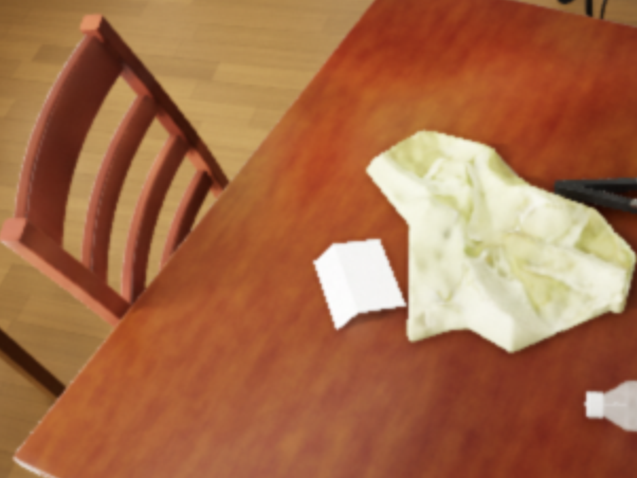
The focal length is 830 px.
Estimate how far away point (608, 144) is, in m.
1.246
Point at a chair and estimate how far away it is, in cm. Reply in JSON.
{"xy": [51, 172], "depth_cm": 114.5}
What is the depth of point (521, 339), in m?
1.073
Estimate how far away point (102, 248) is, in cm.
121.3
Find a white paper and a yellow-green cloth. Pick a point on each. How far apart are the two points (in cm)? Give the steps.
White paper: pixel (341, 278), depth ≈ 115.3 cm
Yellow-green cloth: pixel (466, 223), depth ≈ 117.8 cm
Gap in the image plane ≈ 19.3 cm
Depth gap = 117.8 - 115.3 = 2.5 cm
Total distance = √(gap in the image plane² + depth gap²) = √(19.3² + 2.5²) = 19.5 cm
